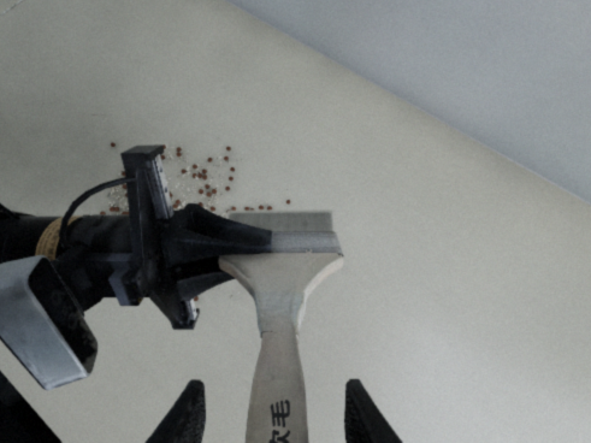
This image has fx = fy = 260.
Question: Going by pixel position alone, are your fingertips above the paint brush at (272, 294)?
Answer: no

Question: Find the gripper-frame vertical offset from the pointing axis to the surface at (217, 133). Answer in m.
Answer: up 0.135

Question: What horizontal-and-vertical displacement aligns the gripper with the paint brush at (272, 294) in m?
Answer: left 0.002, up 0.018

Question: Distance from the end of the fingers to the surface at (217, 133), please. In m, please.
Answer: 0.413

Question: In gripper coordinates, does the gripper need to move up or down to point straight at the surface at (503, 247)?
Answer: down

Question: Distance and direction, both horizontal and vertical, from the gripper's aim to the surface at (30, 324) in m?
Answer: left 0.113, up 0.024

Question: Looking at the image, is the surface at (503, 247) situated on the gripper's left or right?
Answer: right

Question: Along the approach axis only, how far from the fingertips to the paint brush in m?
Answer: 0.052

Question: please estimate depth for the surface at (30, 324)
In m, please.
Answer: 0.121

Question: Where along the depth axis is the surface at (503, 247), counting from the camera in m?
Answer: 0.387

